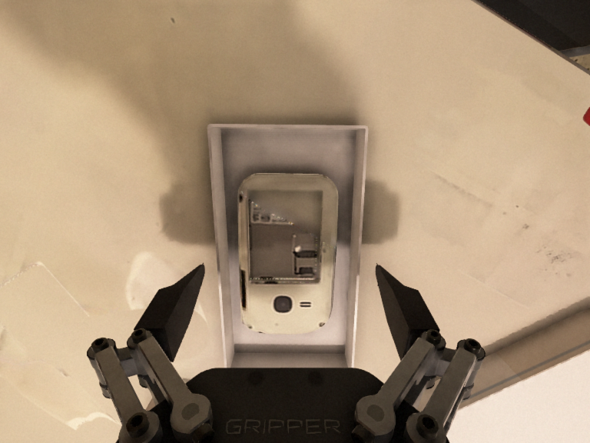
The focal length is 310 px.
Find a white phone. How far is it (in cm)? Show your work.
Location: (265, 270)
Edge pixels: (287, 173), (287, 334)
Span in pixels = 334 - 173 = 161 px
Physical span ≈ 10.1 cm
Depth = focal length * physical span / span in pixels = 310 * 10.1 / 161 = 19.4 cm
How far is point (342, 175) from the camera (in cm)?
19.4
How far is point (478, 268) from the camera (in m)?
0.21
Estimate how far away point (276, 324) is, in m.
0.20
